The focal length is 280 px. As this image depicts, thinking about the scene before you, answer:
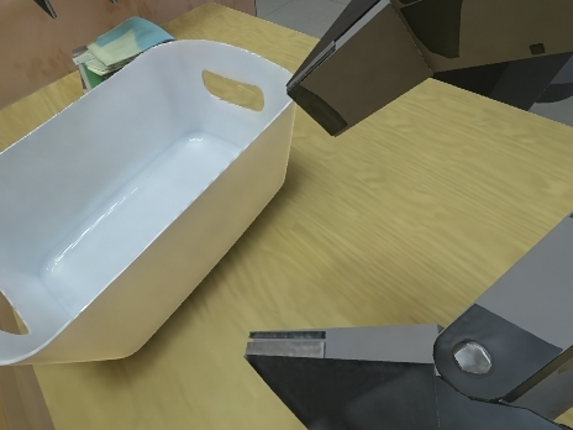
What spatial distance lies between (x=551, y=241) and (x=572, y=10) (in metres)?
0.058

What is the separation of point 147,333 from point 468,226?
323 mm

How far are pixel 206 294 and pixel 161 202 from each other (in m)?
0.141

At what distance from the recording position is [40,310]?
208 millimetres

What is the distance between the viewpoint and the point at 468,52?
0.085 m

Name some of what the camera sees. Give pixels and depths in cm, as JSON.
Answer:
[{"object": "white plastic bin", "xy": [106, 247], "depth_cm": 29.2}]

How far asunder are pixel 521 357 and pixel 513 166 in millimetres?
387

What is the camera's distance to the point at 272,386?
4.7 centimetres

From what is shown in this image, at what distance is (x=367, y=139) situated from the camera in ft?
1.249

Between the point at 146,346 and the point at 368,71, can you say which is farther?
the point at 146,346

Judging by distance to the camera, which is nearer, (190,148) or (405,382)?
(405,382)

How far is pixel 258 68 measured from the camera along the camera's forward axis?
27.7cm

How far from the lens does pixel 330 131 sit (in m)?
0.117

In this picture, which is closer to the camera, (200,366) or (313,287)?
(200,366)

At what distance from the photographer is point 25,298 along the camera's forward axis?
209 millimetres

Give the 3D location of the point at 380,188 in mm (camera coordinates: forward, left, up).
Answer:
(333, -99, 27)

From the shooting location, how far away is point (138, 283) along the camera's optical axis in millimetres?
172

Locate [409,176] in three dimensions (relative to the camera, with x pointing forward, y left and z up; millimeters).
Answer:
(343, -132, 41)
